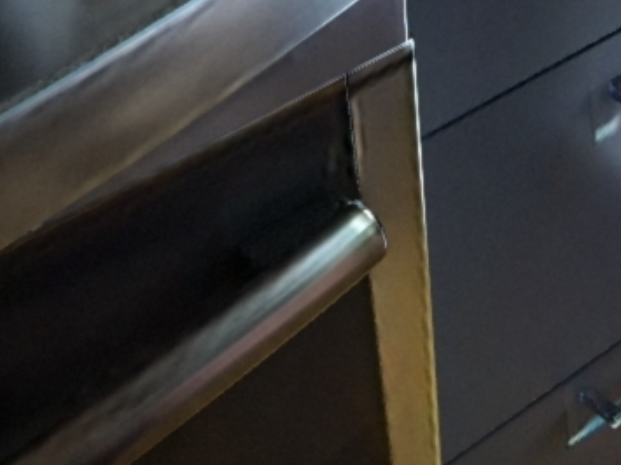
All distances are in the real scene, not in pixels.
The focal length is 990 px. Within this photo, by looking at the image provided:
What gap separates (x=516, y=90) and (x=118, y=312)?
28.4 cm

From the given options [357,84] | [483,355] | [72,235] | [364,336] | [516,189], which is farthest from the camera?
[483,355]

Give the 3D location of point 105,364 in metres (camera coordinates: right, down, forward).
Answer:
(-0.081, 0.052, 0.390)

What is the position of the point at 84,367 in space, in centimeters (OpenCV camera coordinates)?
(-8.8, 5.3, 38.4)

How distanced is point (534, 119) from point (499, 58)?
0.063 metres

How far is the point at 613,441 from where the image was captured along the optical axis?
90.8cm

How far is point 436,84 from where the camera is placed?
51.5 centimetres

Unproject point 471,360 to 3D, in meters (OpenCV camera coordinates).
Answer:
(0.111, 0.089, 0.685)

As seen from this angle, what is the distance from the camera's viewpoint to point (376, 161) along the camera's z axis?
42.0cm

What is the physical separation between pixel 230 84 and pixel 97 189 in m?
0.075

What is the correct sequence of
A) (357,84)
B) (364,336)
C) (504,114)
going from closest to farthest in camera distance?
(357,84) < (364,336) < (504,114)

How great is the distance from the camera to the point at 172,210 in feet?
1.208

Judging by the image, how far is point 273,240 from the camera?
0.392 m

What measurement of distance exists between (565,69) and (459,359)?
0.212 meters

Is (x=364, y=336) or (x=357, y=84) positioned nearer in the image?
(x=357, y=84)

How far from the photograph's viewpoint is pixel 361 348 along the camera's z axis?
0.486 m

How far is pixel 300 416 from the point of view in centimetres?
48.6

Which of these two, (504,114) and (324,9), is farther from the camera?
(504,114)

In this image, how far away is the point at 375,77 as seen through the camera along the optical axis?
393mm

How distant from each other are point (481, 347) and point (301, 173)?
32.7 cm

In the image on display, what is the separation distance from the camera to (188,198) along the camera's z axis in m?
0.370
